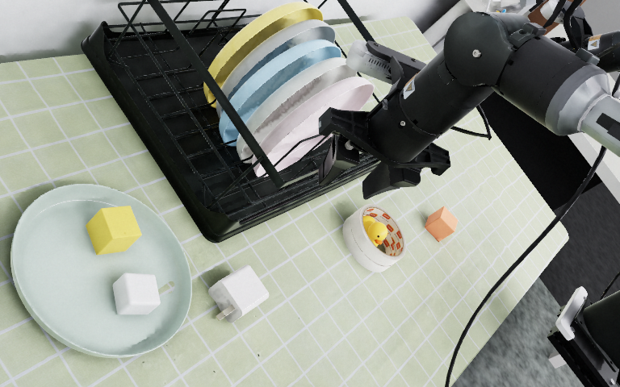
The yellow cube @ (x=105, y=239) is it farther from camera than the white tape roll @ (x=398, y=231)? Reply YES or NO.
NO
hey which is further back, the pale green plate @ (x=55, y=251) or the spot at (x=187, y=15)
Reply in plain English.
The spot at (x=187, y=15) is deeper.
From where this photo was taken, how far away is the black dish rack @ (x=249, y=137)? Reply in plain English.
I'd say 74.8 cm.
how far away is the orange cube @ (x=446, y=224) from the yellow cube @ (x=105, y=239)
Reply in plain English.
roughly 59.9 cm
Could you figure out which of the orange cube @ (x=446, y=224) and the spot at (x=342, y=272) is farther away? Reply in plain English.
The orange cube @ (x=446, y=224), it's more distant.
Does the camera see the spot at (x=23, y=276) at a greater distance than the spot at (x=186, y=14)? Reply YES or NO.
NO
